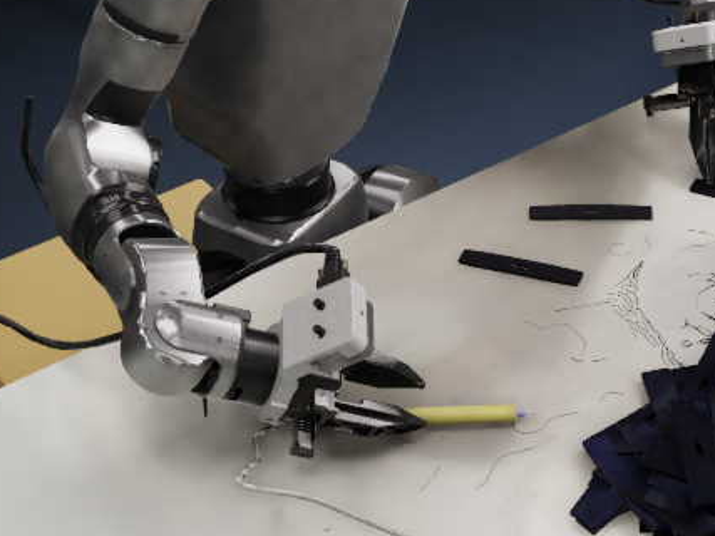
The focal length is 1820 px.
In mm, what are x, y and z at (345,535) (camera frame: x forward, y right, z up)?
(1150, -7, -169)

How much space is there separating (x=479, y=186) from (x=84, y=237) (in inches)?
14.79

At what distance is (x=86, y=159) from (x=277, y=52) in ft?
0.54

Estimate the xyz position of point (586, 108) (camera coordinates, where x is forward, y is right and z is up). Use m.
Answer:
(2.980, 0.374, 0.261)

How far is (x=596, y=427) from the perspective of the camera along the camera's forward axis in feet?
3.99

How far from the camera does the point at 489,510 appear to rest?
115.9cm

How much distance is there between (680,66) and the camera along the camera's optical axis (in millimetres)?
1447

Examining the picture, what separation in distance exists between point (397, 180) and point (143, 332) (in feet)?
1.67

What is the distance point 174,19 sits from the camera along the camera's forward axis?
120.8 cm

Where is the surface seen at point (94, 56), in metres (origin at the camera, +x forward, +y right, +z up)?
(1.230, -0.178, 0.143)

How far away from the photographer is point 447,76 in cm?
309.1

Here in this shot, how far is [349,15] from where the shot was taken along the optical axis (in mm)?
1314

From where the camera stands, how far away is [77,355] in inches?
51.68

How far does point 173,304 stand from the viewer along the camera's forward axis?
3.753ft

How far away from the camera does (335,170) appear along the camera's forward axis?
1536 mm

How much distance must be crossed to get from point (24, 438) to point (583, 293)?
0.41 metres
